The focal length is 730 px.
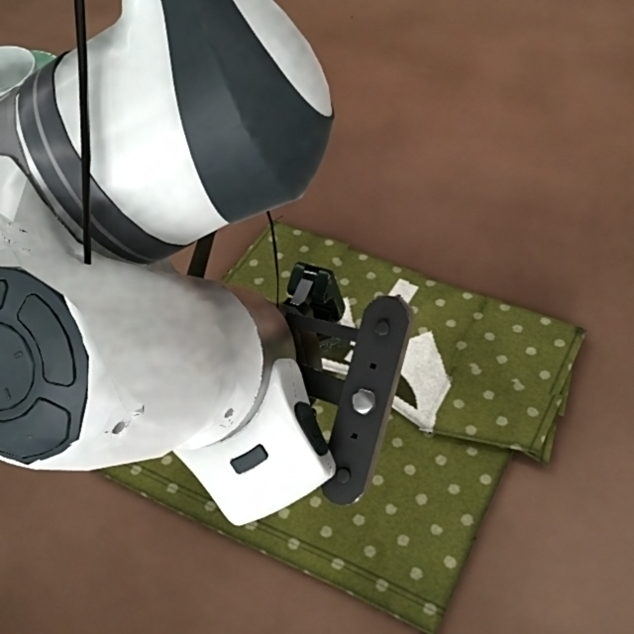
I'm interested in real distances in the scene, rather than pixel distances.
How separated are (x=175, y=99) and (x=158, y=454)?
149 mm

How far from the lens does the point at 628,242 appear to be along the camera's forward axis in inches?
27.27

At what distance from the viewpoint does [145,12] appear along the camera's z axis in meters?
0.273

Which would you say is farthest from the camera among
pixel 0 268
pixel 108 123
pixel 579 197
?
pixel 579 197

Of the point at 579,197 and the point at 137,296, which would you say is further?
the point at 579,197

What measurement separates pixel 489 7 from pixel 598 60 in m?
0.181

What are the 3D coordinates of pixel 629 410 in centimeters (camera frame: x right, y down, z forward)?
(24.8, 7.4, 58.2)

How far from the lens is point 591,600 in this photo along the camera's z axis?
1.628ft

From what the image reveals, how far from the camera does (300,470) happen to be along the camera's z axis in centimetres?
37.8

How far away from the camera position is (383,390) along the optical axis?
400 mm

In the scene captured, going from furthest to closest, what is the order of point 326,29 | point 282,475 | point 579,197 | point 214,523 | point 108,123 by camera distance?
point 326,29 > point 579,197 > point 214,523 > point 282,475 > point 108,123

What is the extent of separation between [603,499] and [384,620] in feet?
0.603

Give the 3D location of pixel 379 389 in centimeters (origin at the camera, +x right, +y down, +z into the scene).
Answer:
(3.4, 4.0, 40.0)

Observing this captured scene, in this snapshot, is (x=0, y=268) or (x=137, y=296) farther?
(x=137, y=296)

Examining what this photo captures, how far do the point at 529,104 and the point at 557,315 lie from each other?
309 mm

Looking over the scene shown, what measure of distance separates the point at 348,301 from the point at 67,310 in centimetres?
43.5

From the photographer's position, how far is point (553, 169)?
2.513ft

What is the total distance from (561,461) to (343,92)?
52.8 centimetres

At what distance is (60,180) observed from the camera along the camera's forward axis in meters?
0.291

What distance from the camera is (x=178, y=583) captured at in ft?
1.752

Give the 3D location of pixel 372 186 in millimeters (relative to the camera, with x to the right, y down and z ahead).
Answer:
(59, -138, 780)

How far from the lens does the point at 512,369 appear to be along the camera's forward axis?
60.1 centimetres

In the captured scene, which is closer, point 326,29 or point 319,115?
point 319,115
